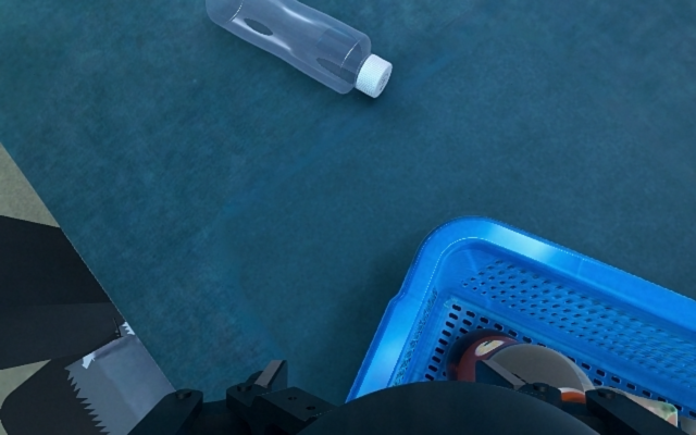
What is the remaining forward travel for the fingers to reach pixel (536, 342)? I need it in inches. Answer: 5.1
What is the remaining forward travel for the fingers to reach the clear water bottle at (282, 28)? I need it in inches. Answer: 4.7
What is the remaining forward travel for the fingers to reach pixel (306, 182)? I need it in inches. Answer: 6.1
What is the remaining forward travel for the fingers to reach pixel (255, 363)? I need it in inches. Answer: 5.7
How far left or right of the fingertips is the clear water bottle at (282, 28)? I need it in inches. Answer: left 2.8
Check whether pixel (255, 363) lies right of the TCP. Answer yes or no. Answer: no
What's the planar correction from the current tool axis to pixel (306, 182)? I need it in inches. Answer: left 2.1, up 4.9
Tell me the sideways distance I'd have to cover to line up with pixel (536, 342). I need it in inches. Answer: right 5.4
